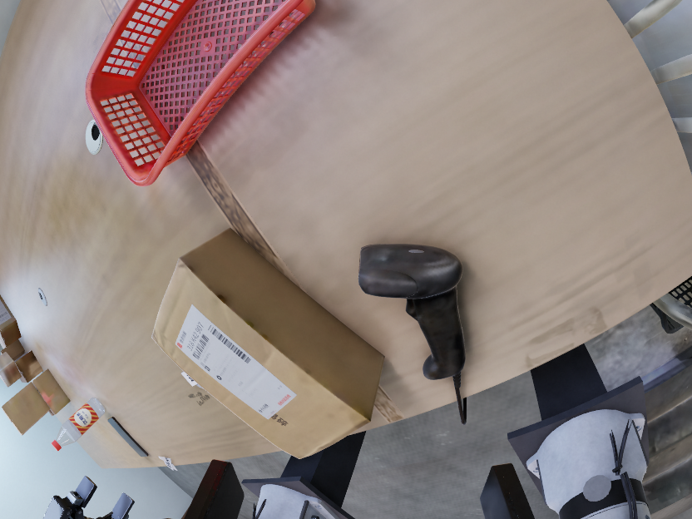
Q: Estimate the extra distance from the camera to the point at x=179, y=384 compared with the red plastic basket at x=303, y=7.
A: 12.4 in
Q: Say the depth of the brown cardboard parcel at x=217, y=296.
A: 11.4 in
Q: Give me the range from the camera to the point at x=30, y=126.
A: 18.0 in
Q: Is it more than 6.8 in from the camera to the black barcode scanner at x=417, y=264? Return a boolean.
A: True
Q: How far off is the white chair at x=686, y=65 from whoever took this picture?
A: 5.8 in
